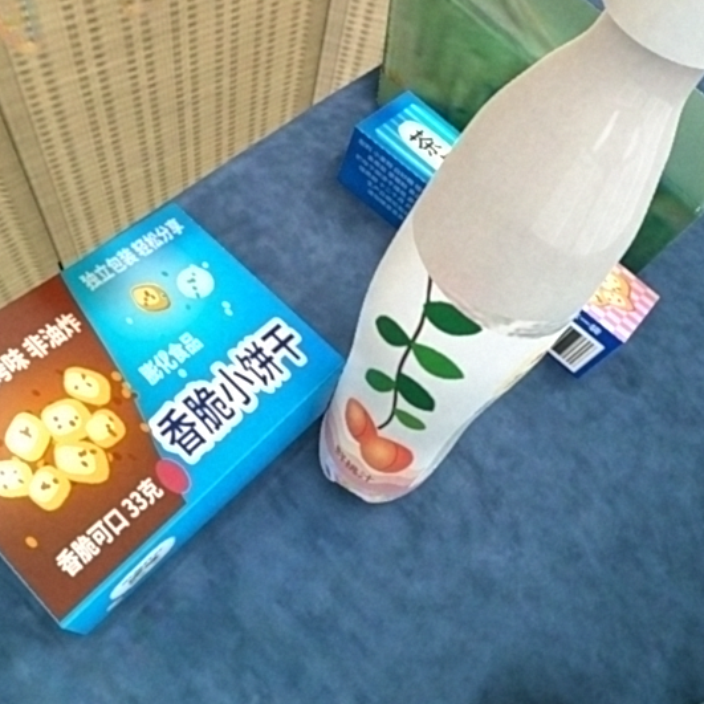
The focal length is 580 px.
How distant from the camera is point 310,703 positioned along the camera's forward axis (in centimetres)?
25.0

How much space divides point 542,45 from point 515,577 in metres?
0.34

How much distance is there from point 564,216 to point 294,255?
0.838 feet

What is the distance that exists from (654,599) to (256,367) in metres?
0.25

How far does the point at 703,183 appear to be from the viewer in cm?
37.5

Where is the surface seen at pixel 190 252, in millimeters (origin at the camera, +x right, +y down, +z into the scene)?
(-81, -49, 290)

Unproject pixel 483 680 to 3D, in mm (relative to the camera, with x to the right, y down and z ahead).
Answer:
(63, 158, 274)

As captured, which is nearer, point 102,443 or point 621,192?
point 621,192

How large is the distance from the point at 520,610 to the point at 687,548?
0.12 meters

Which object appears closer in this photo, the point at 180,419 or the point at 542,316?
the point at 542,316

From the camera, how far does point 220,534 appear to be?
277 millimetres

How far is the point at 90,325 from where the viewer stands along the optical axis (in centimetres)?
25.6

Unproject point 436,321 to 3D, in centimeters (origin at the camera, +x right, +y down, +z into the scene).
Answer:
(2.5, -0.9, 17.4)

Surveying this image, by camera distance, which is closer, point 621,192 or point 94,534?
point 621,192

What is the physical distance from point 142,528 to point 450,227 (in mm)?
159

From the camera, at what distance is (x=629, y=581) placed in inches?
12.60

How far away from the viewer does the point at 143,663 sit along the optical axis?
0.792ft

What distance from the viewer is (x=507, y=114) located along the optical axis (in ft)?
0.48

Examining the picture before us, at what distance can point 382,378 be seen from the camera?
208 mm

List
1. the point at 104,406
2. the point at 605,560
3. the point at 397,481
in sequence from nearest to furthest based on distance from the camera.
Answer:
1. the point at 104,406
2. the point at 397,481
3. the point at 605,560

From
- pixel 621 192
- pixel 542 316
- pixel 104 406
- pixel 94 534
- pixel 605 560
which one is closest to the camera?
pixel 621 192

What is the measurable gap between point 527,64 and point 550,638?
34.5cm

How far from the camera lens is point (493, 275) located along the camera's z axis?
0.504 ft
